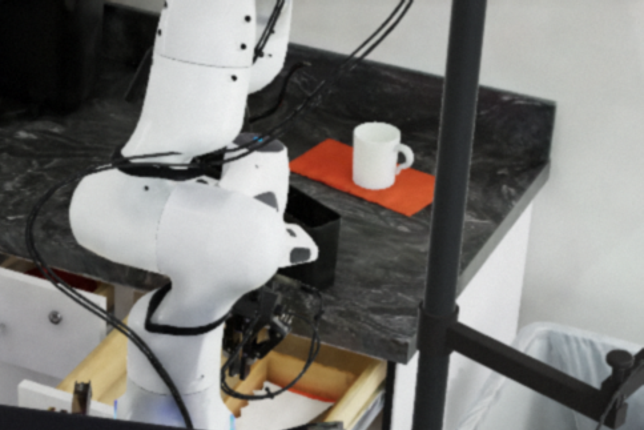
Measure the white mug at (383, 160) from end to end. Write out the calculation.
True size ~ 10.5 cm
Edge pixels: (383, 122), (383, 188)
Apparent size = 188 - 122 = 66 px
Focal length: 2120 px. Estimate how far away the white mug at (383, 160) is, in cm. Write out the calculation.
Distance from the camera = focal length * true size / apparent size = 2120 * 10.5 / 66 = 337.3 cm
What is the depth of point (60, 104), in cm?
348.8
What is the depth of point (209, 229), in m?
2.327
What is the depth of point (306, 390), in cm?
308.3
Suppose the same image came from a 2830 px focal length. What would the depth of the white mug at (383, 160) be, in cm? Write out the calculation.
Distance from the camera = focal length * true size / apparent size = 2830 * 10.5 / 66 = 450.2 cm
